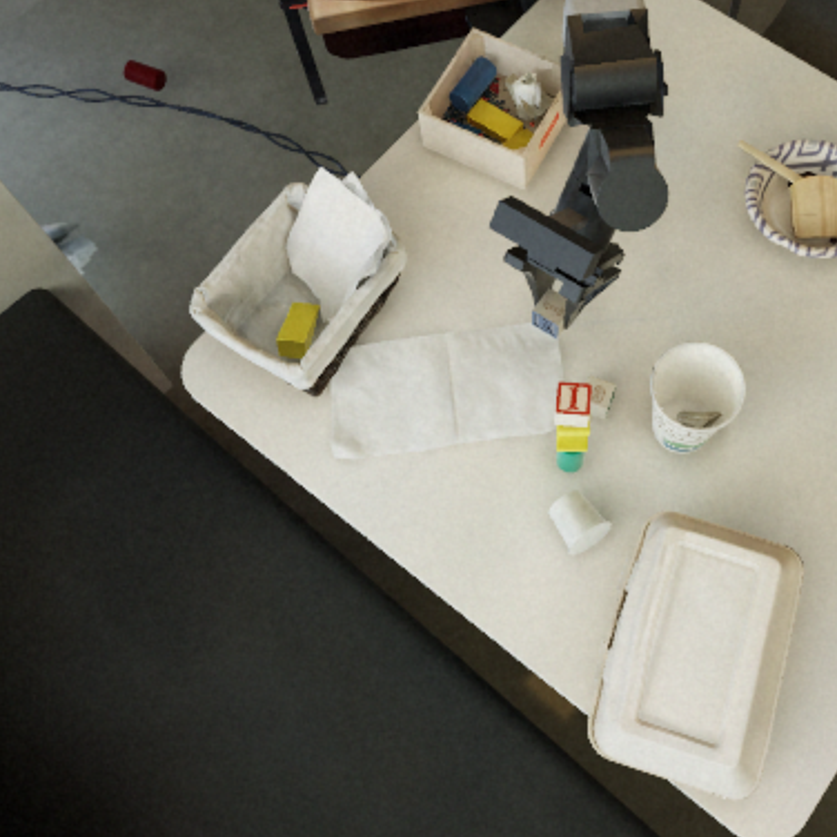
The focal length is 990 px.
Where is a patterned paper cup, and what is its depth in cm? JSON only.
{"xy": [720, 386], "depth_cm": 97.3}
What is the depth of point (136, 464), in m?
1.260
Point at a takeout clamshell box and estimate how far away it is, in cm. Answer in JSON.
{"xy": [660, 686], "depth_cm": 85.5}
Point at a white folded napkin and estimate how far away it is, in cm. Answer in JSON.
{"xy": [404, 404], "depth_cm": 102.4}
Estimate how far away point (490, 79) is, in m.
1.151
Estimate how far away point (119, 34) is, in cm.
208.6
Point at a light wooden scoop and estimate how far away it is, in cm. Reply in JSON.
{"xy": [826, 212], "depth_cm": 110.0}
